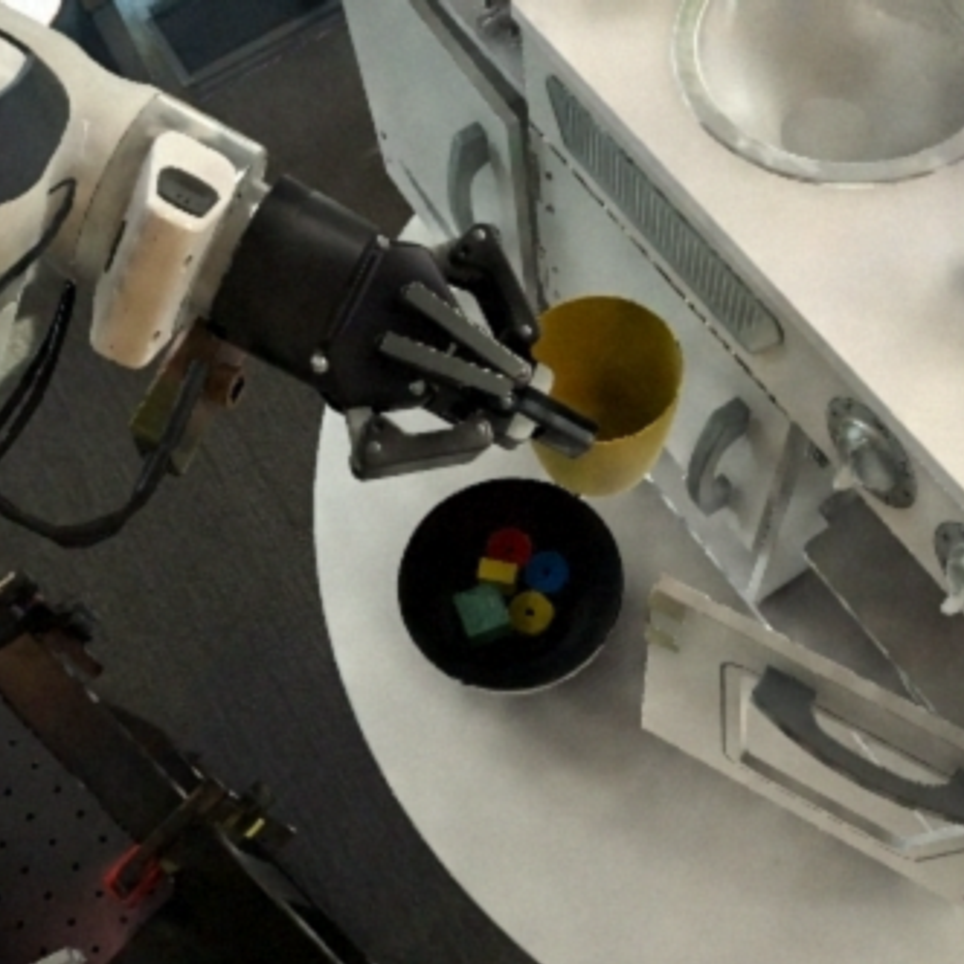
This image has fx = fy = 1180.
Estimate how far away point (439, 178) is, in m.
0.882
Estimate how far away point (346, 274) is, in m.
0.478
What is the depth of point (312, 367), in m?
0.495
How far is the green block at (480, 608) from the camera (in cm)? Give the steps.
Physical size ≈ 4.6 cm
Edge pixels: (473, 587), (493, 641)
Size in the image = √((493 − 473)² + (641 − 587)²) = 58 px
Distance from the camera = focal length × physical size / size in the image = 1180 × 4.6 / 58 = 93.6 cm
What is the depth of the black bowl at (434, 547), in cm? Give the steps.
Physical size ≈ 17.1 cm
Edge pixels: (432, 663), (589, 506)
Size in the image = √((589 − 432)² + (663 − 506)²) = 222 px
Distance from the camera = focal length × physical size / size in the image = 1180 × 17.1 / 222 = 90.9 cm
